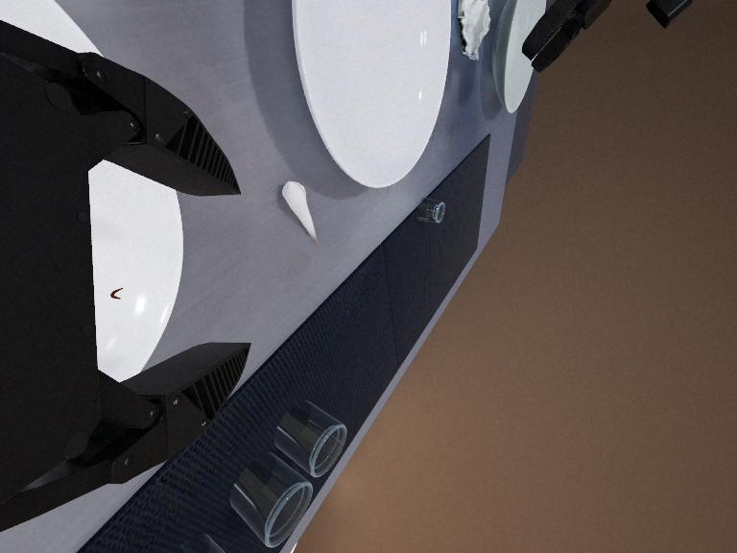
Distance of the dark mat at (449, 243) from the lens? Answer in cm. -> around 90 centimetres
How much deeper does the small glass at (426, 208) sit in the image than the spot at pixel (160, 159)? Answer in cm. -> around 53 centimetres
Depth estimate for the spot at pixel (32, 100), please. Answer in cm. -> around 6 centimetres
